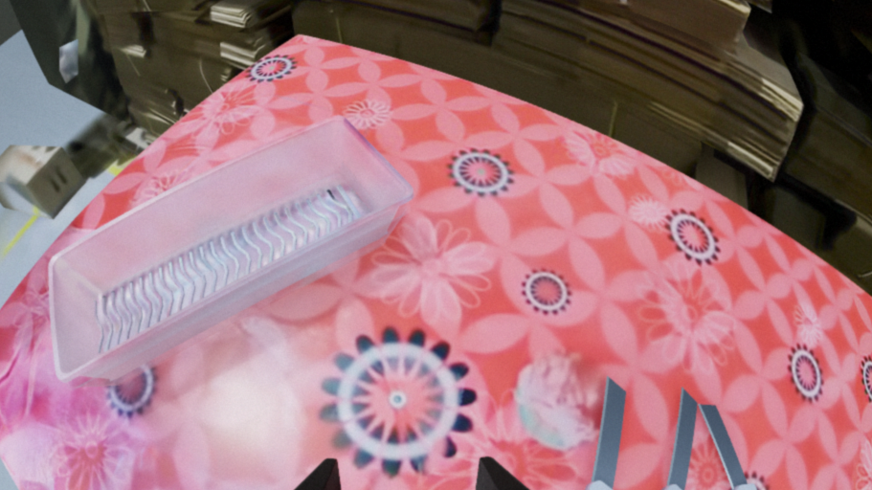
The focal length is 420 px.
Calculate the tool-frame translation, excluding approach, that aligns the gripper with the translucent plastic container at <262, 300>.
Left by 9.9 cm, then down by 1.9 cm
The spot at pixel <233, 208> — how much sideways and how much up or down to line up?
Left by 14.2 cm, then up by 3.7 cm
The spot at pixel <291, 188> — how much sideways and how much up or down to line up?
Left by 9.6 cm, then up by 5.0 cm
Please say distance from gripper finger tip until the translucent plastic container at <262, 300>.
21.0 cm
